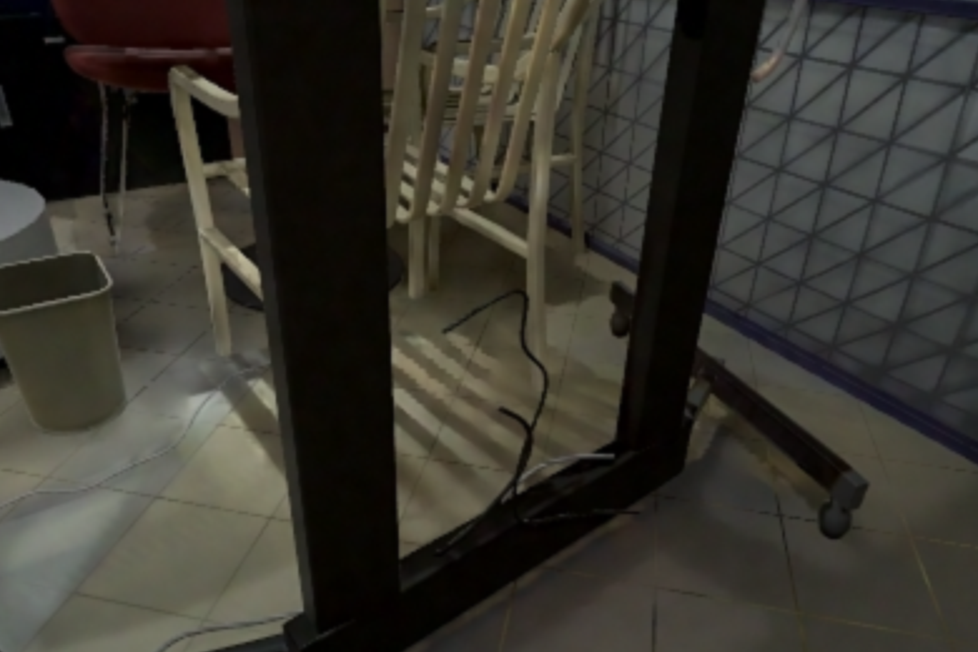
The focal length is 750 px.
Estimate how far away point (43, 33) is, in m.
2.137
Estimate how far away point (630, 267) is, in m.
2.018
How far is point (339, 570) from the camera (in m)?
0.793
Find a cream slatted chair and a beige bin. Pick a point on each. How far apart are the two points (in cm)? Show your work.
Cream slatted chair: pixel (537, 68), depth: about 119.5 cm
Beige bin: pixel (43, 319), depth: about 122.2 cm
Gap across the image: about 89.7 cm
Depth gap = 122.2 - 119.5 = 2.7 cm
Distance = sqrt(gap across the image^2 + depth gap^2) = sqrt(89.7^2 + 2.7^2) = 89.7 cm
